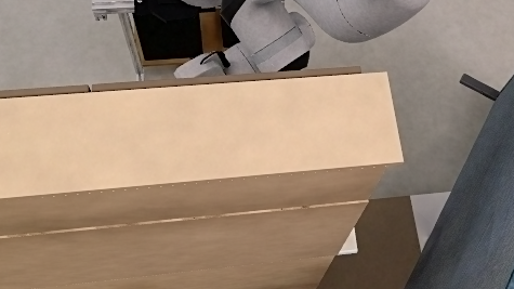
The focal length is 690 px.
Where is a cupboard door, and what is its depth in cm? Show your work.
Pixel: (105, 87)
Opposite edges: (92, 88), (361, 70)
Size in pixels = sqrt((361 - 92)^2 + (88 - 70)^2) = 270 px
Real size: about 29.2 cm
Distance = focal length * real size / size in pixels = 690 * 29.2 / 270 = 74.6 cm
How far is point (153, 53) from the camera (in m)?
1.847
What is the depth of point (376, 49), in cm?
207.8
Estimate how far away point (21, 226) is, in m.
0.770
